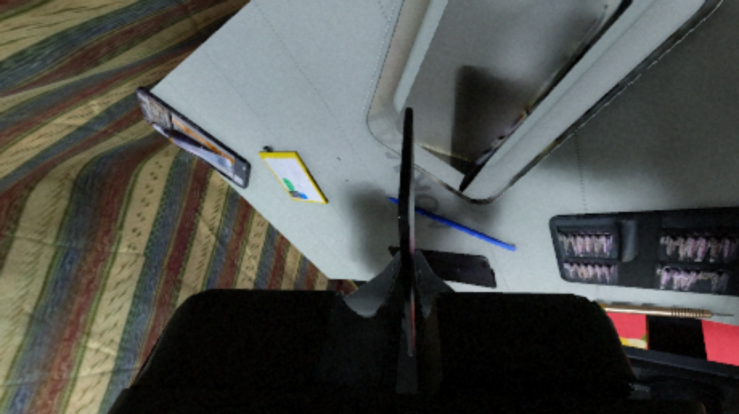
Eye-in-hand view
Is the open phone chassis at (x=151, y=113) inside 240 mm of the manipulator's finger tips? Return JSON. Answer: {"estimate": false}
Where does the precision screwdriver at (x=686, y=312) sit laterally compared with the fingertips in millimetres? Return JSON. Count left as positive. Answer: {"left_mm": -259}
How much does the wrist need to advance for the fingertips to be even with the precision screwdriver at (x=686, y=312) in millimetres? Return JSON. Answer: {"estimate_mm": 38}
